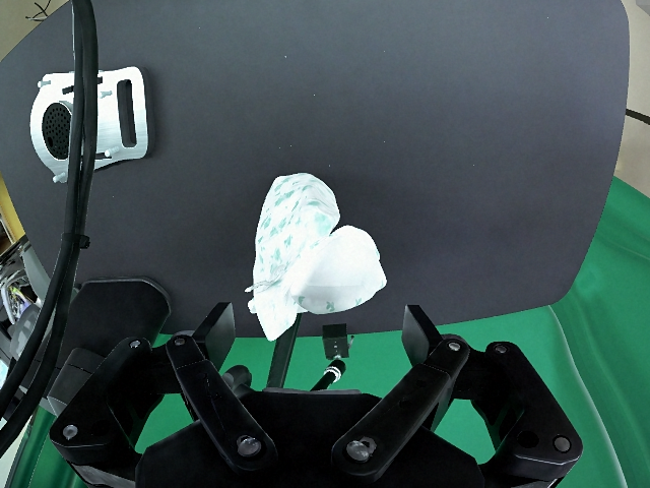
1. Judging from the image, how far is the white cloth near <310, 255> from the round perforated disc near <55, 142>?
Estimated: 418 mm.
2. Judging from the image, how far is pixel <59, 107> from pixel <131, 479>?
Estimated: 447 mm.
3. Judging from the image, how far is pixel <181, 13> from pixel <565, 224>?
Estimated: 703 mm.
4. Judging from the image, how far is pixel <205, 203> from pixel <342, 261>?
Estimated: 278 mm.
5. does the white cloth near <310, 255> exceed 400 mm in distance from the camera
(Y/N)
N
